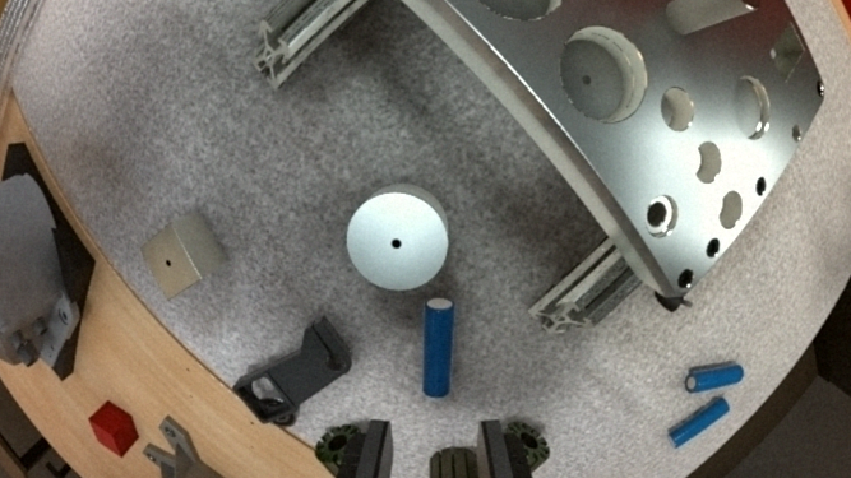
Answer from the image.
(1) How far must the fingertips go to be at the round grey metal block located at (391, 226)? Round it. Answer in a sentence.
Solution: From the fingertips, the distance to the round grey metal block located at (391, 226) comes to 0.10 m.
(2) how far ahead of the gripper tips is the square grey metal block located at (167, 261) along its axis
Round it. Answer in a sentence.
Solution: The square grey metal block located at (167, 261) lies ahead of the gripper tips, along the gripper axis, by 0.07 m.
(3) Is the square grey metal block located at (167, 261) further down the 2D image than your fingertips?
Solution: No.
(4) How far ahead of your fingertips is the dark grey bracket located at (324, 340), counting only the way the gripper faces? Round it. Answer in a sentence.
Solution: The forward distance from the fingertips along the tool axis to the dark grey bracket located at (324, 340) is 0.09 m.
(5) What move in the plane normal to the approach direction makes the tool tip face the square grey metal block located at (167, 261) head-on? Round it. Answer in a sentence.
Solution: For the TCP to aim directly at the square grey metal block located at (167, 261), the required in-plane correction is 0.16 m to the left and 0.04 m up.
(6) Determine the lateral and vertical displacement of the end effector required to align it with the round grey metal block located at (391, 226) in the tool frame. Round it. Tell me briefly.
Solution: Go 0.02 m to the left and 0.06 m up.
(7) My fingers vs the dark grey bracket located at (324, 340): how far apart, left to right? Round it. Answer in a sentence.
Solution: For the fingers to line up with the dark grey bracket located at (324, 340), the hand should shift 0.07 m to the left.
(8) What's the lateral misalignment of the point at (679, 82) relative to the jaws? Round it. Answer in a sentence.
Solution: The horizontal offset in the image from the tool tip to the point at (679, 82) is 0.10 m to the right.
